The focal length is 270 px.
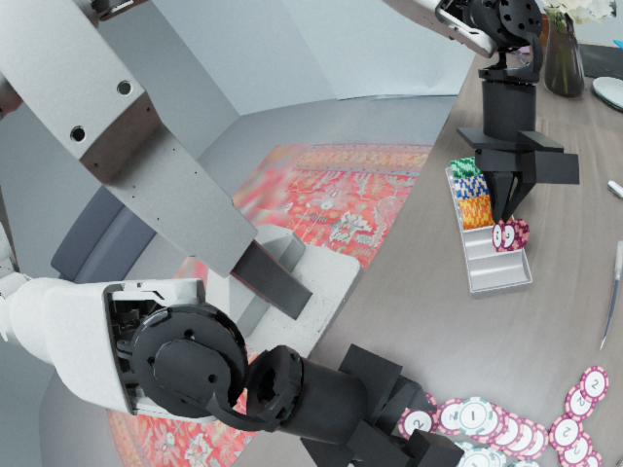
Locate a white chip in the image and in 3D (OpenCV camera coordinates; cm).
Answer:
(465, 415), at (14.9, 17.6, 18.9)

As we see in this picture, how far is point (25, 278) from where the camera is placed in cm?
25.6

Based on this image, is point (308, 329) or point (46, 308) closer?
point (46, 308)

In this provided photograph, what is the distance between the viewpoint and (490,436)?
6.37 inches

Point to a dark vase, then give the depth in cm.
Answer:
[564,85], 31.8 cm

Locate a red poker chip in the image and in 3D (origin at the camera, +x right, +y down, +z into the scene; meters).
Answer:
(446, 422), at (0.134, 0.188, 0.198)

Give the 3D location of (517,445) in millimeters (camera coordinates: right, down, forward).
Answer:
(192, 197, 143)

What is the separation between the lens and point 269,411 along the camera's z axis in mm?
122

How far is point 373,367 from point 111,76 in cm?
58.0

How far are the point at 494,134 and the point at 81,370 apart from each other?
0.392 meters

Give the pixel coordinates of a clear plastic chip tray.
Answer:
[499,266]

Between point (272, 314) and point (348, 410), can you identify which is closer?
point (348, 410)

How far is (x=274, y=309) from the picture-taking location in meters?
1.035

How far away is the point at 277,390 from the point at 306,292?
83.4cm

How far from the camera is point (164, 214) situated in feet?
1.761

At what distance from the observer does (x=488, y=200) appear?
0.281 meters

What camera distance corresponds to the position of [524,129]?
179mm

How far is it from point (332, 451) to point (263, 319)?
91.7 cm

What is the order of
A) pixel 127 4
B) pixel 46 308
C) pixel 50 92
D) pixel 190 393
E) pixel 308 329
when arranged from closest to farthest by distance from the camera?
pixel 190 393, pixel 46 308, pixel 50 92, pixel 127 4, pixel 308 329

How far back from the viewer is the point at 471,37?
0.163 meters

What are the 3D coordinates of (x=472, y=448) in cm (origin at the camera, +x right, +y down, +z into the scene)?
(15.3, 20.4, 16.6)
